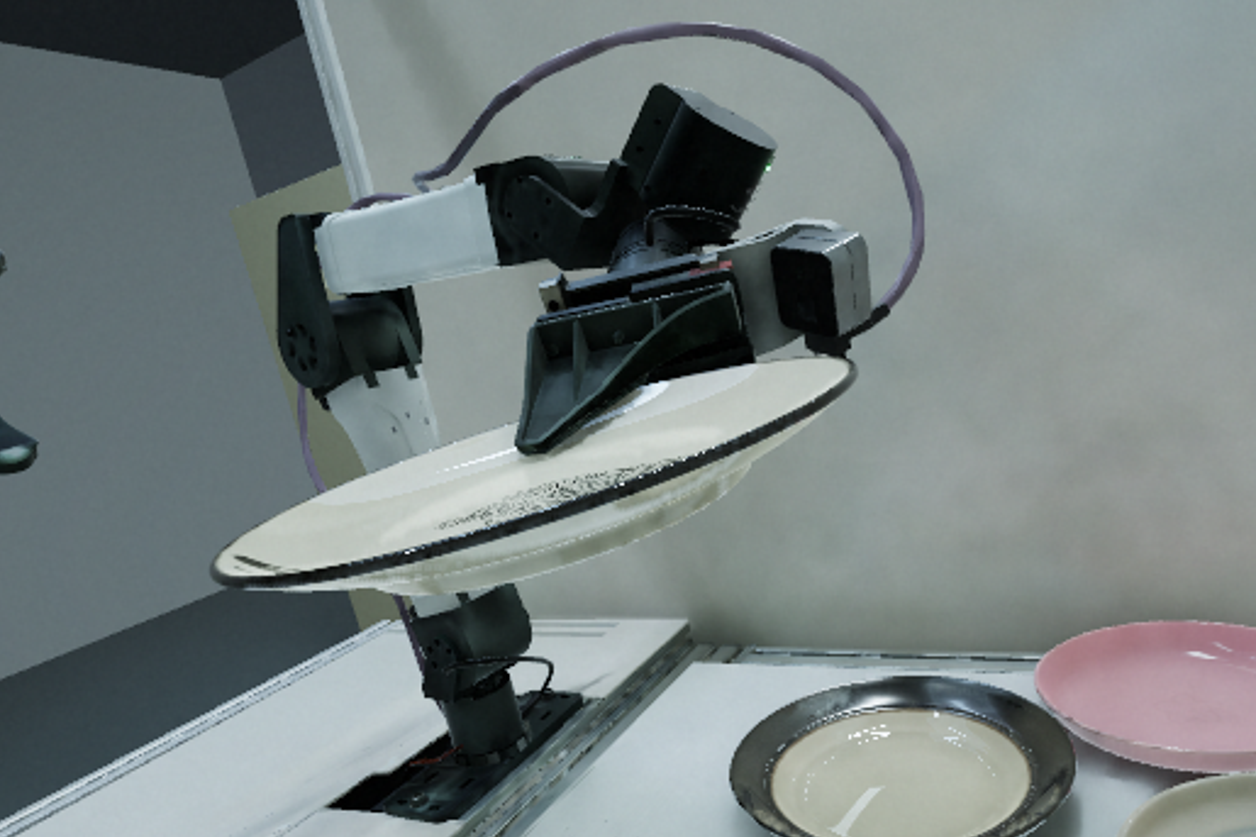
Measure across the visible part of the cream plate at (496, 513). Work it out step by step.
Real size ≈ 15.4 cm
Edges: (235, 587), (831, 404)
Size in pixels = √((831 − 235)² + (587 − 404)²) = 623 px
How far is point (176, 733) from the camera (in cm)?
93.0
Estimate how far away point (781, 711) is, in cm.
64.9
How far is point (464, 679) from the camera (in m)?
0.663
